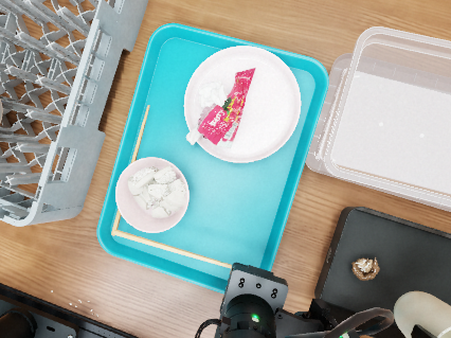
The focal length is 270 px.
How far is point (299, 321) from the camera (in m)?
0.288
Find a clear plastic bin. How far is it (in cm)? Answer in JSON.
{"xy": [438, 98], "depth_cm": 40.5}
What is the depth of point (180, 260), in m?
0.462
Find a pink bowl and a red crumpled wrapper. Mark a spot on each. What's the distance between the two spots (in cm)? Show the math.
Pink bowl: pixel (149, 225), depth ≈ 43.2 cm
Red crumpled wrapper: pixel (226, 116), depth ≈ 40.6 cm
Gap in the image plane ≈ 21.2 cm
Depth gap = 43.2 − 40.6 = 2.6 cm
Total distance = √(gap in the image plane² + depth gap²) = √(21.2² + 2.6²) = 21.4 cm
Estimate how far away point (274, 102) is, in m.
0.436
